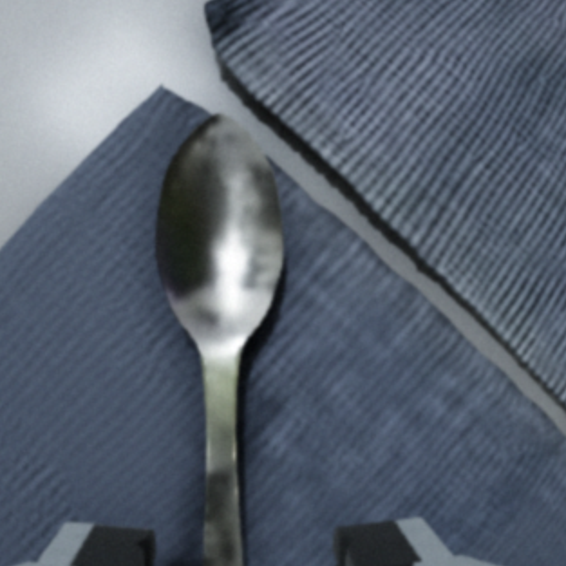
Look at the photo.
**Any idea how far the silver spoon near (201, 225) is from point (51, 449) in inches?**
2.7 inches.

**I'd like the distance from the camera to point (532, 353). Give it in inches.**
5.4 inches.

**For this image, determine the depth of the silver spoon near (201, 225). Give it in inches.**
5.0 inches.

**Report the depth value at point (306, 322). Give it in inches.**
5.2 inches.

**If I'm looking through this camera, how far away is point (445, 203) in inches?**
5.4 inches.

